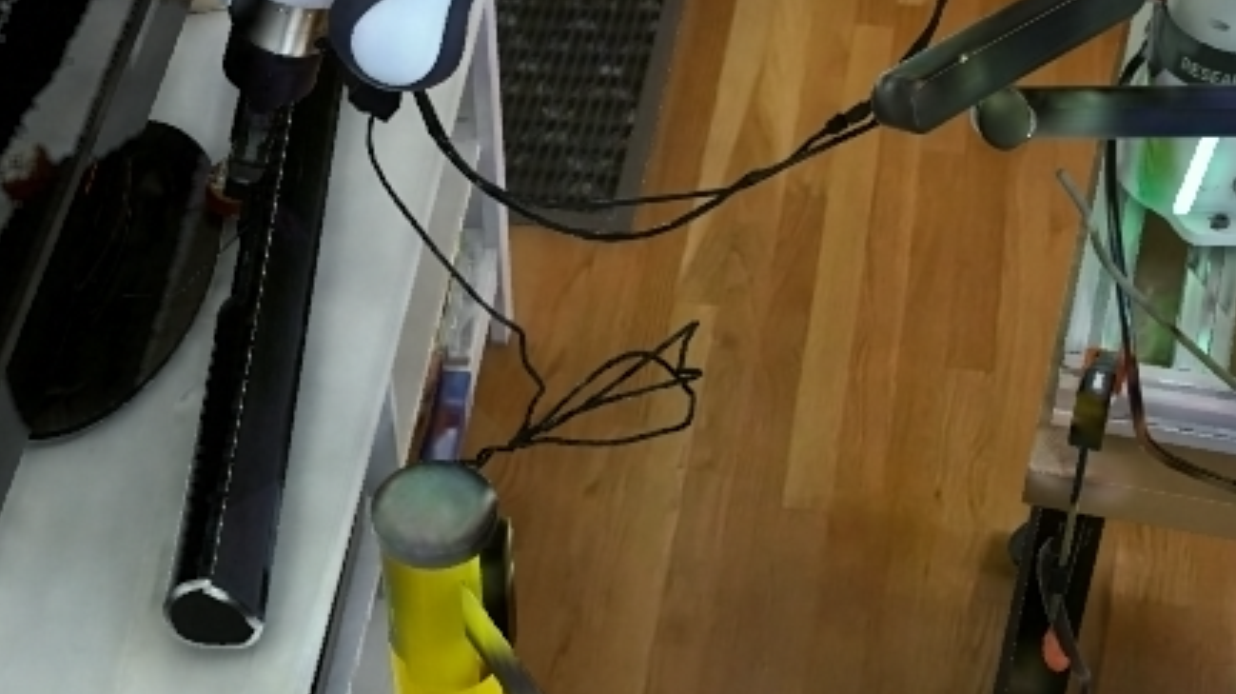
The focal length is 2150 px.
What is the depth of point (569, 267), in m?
2.785
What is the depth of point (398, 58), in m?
1.525
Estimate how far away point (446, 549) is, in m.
1.129
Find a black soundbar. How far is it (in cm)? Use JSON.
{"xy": [229, 444], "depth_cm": 162.9}
